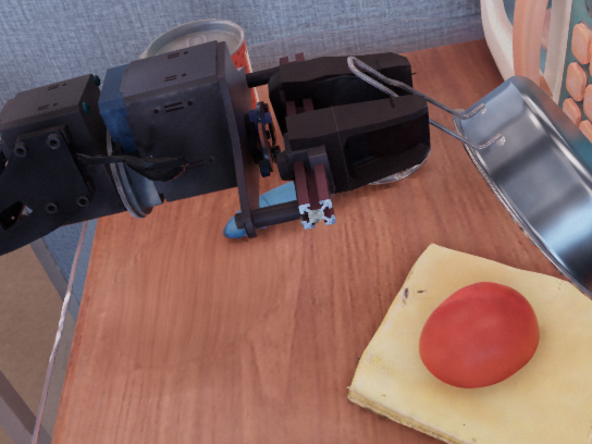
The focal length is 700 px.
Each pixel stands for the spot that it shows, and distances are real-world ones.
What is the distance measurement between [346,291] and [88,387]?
0.482 ft

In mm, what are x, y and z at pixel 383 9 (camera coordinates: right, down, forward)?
(75, -182, 598)

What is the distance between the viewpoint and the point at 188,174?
0.245m

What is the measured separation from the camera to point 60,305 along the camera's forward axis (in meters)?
1.416

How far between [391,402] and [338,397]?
28 mm

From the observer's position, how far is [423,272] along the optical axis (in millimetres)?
375

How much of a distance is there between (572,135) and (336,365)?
0.157 m

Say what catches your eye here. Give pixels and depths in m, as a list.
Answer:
- red tomato (481, 315): 0.315 m

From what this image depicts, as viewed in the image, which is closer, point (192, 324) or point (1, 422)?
point (192, 324)

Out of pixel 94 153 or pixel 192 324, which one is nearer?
pixel 94 153

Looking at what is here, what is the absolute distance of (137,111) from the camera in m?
0.227

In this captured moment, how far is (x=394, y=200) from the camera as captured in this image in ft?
1.410

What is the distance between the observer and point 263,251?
1.362 feet

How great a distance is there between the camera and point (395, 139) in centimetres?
24.0

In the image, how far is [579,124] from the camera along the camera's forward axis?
1.252 ft

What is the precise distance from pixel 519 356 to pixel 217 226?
20.0 cm

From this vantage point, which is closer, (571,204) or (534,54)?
(571,204)

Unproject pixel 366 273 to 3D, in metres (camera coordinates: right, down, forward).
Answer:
(0.039, 0.029, 0.390)
